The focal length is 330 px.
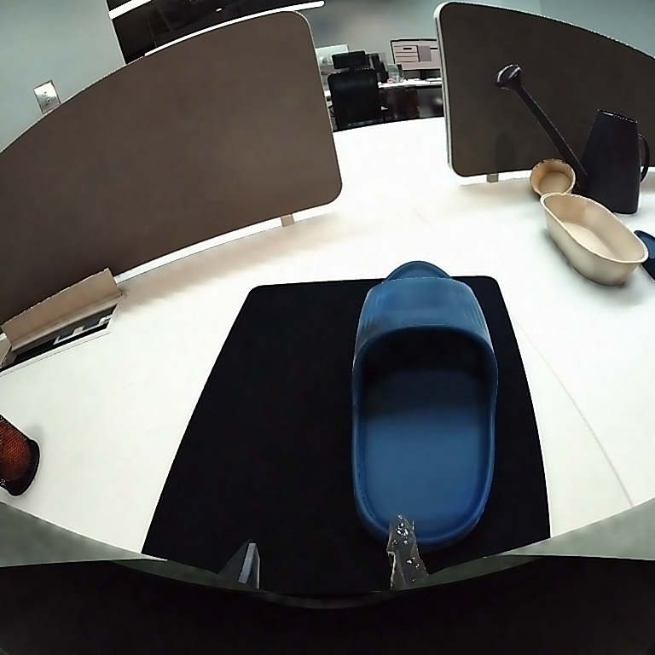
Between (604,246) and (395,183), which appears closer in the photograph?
(604,246)

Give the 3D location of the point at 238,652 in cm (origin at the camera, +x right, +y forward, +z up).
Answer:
(-0.5, 1.1, -1.8)

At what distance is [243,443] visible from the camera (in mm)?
252

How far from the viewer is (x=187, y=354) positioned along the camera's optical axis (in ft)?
1.14

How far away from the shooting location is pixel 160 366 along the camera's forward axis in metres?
0.34

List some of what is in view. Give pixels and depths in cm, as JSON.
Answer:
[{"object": "beige open tub", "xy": [584, 247], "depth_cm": 27.3}, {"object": "black mesh pen holder", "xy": [23, 482], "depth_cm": 23.4}, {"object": "dark watering can", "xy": [611, 183], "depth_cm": 37.1}, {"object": "tan bowl", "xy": [553, 172], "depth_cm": 44.1}]

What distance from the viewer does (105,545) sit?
0.037 feet

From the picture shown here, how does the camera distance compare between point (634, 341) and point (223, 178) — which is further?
point (223, 178)

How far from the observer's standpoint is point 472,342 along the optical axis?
258 mm

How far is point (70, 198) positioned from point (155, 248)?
18.4cm

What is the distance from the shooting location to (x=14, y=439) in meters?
0.24

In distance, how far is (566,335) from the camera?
0.26 metres

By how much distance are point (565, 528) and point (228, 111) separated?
582mm

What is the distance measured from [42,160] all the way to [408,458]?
63.5 cm

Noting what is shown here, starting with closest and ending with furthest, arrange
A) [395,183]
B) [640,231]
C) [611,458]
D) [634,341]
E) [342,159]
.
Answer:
[611,458], [634,341], [640,231], [395,183], [342,159]

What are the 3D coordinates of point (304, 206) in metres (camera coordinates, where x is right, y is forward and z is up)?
(-0.038, 0.504, 0.196)

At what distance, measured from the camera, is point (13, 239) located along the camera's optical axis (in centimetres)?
39.0

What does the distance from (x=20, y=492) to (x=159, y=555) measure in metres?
0.24
